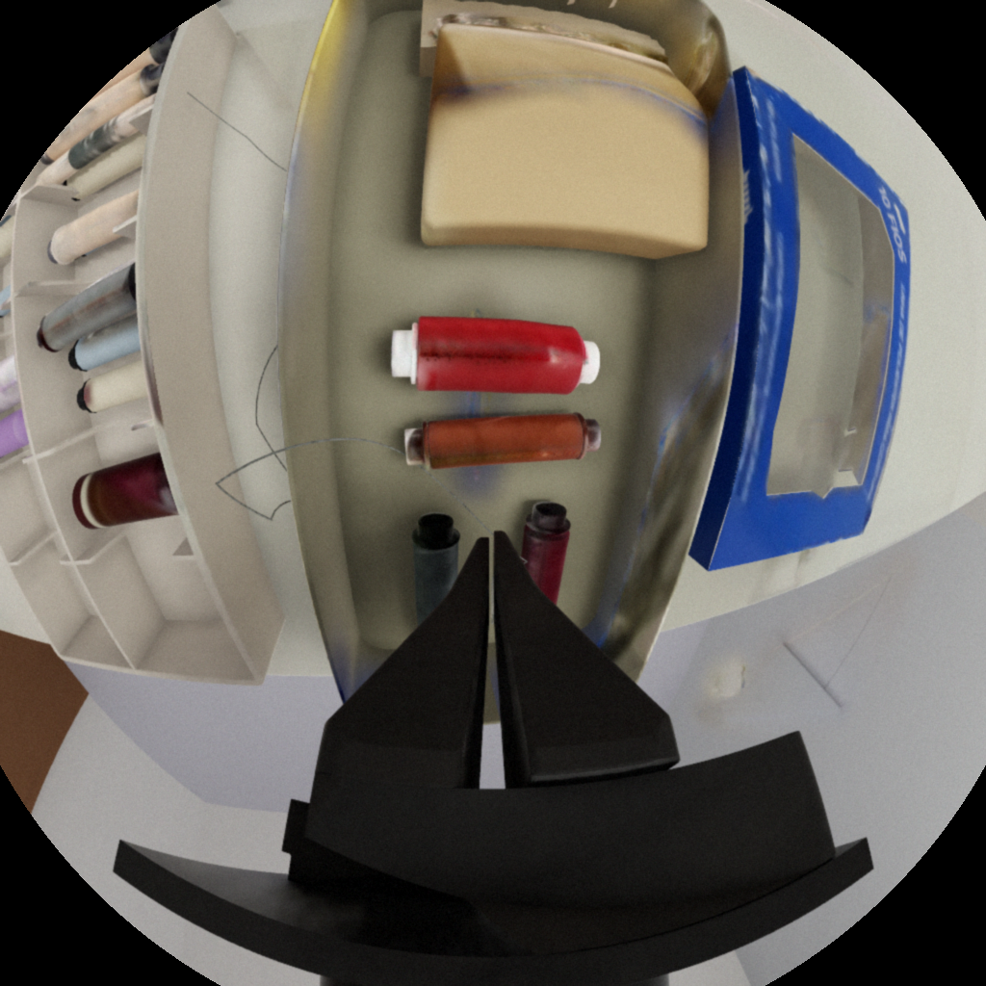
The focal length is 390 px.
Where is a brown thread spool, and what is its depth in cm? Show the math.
Position in the image: (492, 442)
Edge pixels: (405, 447), (600, 434)
Span in the image = √((600 − 405)² + (447 − 434)²) = 195 px
True span ≈ 6.0 cm
Distance = focal length × true span / span in the image = 390 × 6.0 / 195 = 12.0 cm
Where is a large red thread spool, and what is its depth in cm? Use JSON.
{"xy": [493, 352], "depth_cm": 9.5}
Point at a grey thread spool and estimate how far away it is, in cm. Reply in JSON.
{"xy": [111, 291], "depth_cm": 5.9}
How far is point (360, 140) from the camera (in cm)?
7.9
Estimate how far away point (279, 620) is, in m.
0.135
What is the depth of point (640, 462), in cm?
13.3
